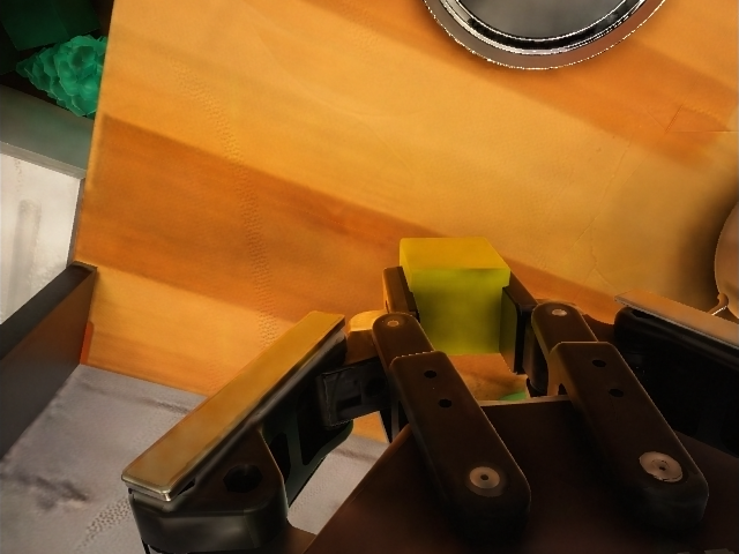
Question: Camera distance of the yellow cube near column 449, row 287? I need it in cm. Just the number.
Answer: 15

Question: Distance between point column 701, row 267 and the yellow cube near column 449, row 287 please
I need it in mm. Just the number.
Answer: 143

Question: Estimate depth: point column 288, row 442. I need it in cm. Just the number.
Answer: 10

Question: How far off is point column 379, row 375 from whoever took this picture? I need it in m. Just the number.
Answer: 0.12

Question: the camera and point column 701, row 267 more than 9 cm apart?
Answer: yes

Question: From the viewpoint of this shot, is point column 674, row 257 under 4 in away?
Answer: no

